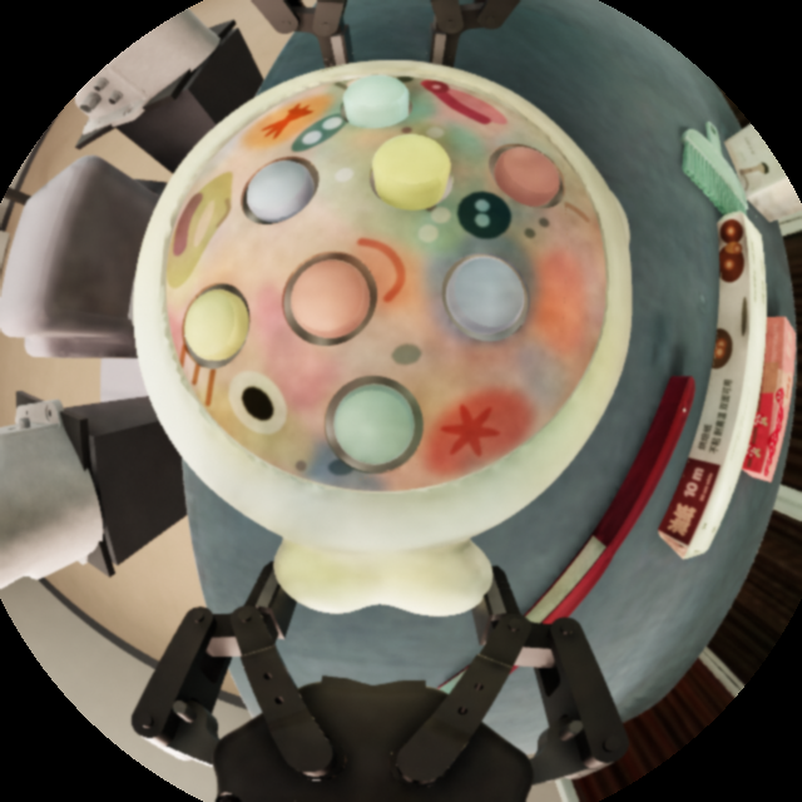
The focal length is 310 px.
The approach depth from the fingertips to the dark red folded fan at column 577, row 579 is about 0.024m.
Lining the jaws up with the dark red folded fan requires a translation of 0.131m to the right and 0.053m down.
